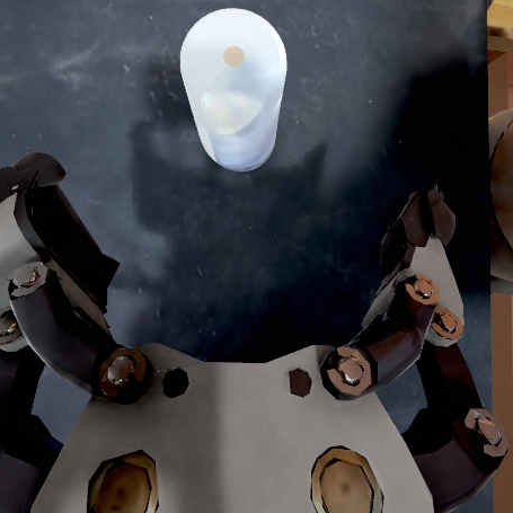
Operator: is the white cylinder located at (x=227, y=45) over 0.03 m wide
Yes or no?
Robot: yes
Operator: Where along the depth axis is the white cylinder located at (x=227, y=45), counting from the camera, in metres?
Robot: 0.163
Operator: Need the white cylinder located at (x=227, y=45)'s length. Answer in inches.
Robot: 3.9
